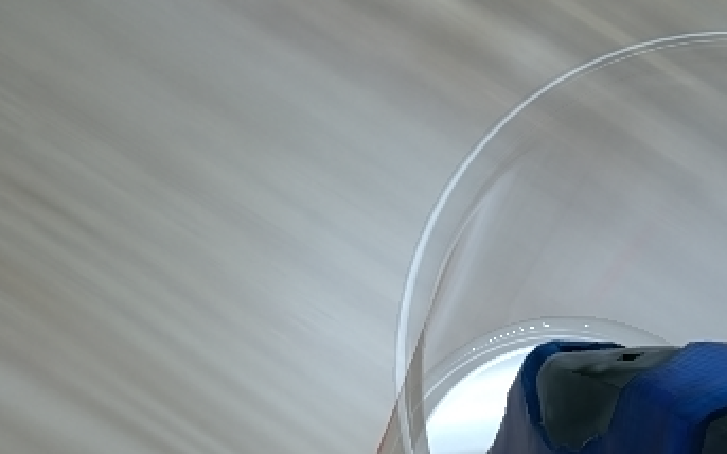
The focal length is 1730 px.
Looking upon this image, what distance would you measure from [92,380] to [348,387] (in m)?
0.039

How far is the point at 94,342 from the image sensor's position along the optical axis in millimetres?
263

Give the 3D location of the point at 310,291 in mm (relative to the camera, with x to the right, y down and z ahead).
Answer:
(-8, 10, 269)

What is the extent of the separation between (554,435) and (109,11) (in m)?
0.191

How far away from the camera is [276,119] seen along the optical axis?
0.277m

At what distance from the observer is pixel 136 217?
0.885 feet

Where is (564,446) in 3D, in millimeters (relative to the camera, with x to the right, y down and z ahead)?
(12, 13, 101)

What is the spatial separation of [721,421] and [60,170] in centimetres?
19.5

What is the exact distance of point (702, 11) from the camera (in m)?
0.290

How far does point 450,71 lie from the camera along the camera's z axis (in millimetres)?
282

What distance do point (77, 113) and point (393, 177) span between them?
0.051 m

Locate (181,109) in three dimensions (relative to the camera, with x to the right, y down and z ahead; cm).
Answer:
(-2.9, -1.9, 27.6)

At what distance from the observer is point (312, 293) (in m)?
0.269

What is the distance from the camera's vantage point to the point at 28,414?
10.18 inches

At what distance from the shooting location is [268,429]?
26.1 cm

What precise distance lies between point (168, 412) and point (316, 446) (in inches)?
0.90

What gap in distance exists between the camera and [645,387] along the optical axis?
0.092m
